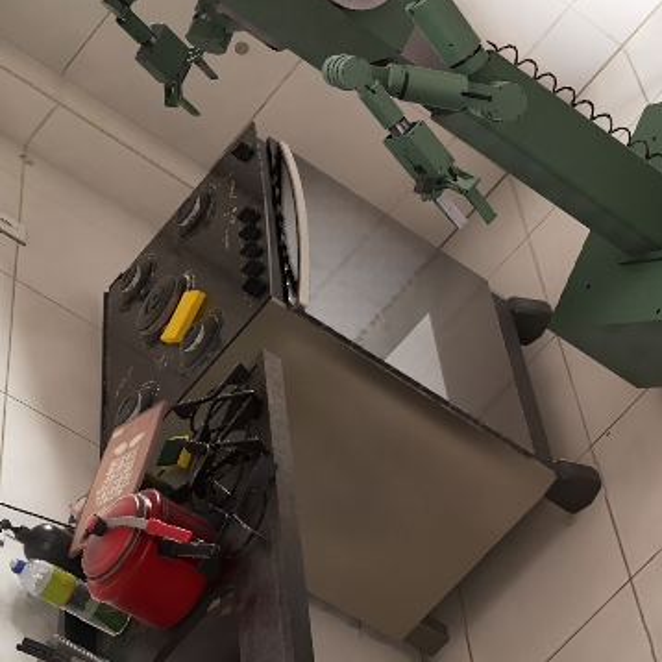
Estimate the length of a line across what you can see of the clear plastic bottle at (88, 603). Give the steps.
Actual span ≈ 22.4 cm
Edges: (24, 569), (127, 624)
Span in pixels = √((127 − 24)² + (624 − 569)²) = 117 px
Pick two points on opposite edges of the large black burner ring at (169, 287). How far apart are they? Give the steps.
Actual span ≈ 14.1 cm
Edges: (139, 330), (171, 276)
Span in pixels = √((171 − 139)² + (330 − 276)²) = 63 px
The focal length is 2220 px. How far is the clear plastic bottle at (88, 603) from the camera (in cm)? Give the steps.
Distance from the camera = focal length × actual span ÷ span in pixels = 2220 × 22.4 ÷ 117 = 425.0 cm
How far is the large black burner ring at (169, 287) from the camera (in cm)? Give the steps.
Distance from the camera = focal length × actual span ÷ span in pixels = 2220 × 14.1 ÷ 63 = 496.9 cm
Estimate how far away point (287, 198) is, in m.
4.929
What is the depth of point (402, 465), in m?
4.763
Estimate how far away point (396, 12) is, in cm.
412.1
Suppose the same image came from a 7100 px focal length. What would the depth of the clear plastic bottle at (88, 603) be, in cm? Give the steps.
Distance from the camera = focal length × actual span ÷ span in pixels = 7100 × 22.4 ÷ 117 = 1359.3 cm
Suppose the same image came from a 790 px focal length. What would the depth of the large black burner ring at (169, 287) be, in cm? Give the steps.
Distance from the camera = focal length × actual span ÷ span in pixels = 790 × 14.1 ÷ 63 = 176.8 cm
